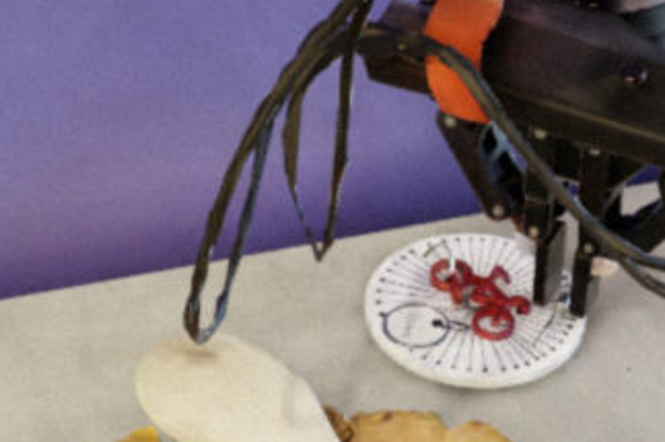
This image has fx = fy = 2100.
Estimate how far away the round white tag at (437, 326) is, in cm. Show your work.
Actual size ≈ 4.0 cm
Opposite edges: (383, 326), (470, 326)
Apparent size = 470 - 383 = 87 px
Distance from the camera = focal length * actual size / apparent size = 2100 * 4.0 / 87 = 96.6 cm
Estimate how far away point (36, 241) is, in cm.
96.1
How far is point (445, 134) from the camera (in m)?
0.939
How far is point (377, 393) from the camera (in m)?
0.944
